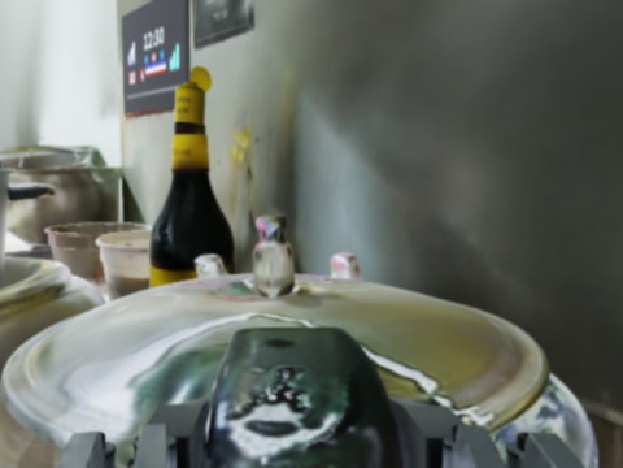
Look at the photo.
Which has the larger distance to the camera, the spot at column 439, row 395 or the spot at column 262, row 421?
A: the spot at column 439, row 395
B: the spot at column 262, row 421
A: the spot at column 439, row 395
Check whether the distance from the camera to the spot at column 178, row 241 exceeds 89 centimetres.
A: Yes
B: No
B: No
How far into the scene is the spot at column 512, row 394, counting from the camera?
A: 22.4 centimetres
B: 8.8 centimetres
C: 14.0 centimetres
A: 22.4 centimetres
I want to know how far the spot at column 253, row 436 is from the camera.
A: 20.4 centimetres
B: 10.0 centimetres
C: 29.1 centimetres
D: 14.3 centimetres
D: 14.3 centimetres
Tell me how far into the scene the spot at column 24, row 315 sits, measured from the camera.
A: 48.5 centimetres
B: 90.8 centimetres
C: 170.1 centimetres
A: 48.5 centimetres
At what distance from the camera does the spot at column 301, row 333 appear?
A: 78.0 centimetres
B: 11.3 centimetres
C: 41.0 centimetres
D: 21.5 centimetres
D: 21.5 centimetres
